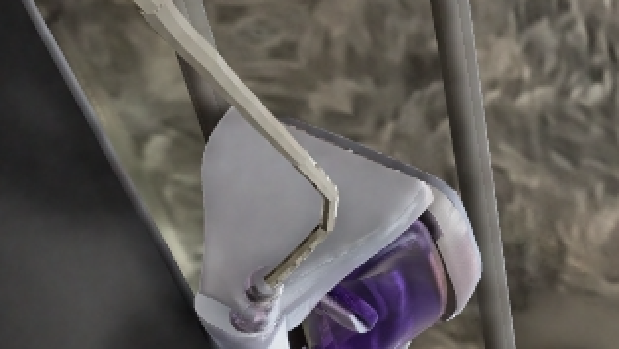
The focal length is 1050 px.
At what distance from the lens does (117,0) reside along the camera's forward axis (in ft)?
2.556

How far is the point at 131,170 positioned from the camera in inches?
29.31

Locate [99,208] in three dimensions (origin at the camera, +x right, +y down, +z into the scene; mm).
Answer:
(-92, 15, 459)

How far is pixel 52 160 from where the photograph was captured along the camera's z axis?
1.517 feet

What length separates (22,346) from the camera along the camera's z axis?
17.26 inches

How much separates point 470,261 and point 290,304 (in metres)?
0.119

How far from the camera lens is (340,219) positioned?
44.2 cm

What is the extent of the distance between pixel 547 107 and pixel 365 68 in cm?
13.6

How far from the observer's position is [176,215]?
73.8 centimetres

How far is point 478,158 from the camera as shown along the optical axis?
0.583 meters

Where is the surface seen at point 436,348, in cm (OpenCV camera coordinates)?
(8.8, 12.1, 73.0)

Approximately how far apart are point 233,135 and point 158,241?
5.9cm

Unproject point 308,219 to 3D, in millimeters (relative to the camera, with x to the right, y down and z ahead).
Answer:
(-1, 19, 446)

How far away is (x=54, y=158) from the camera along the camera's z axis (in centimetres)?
46.3

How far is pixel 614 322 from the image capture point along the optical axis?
747 millimetres
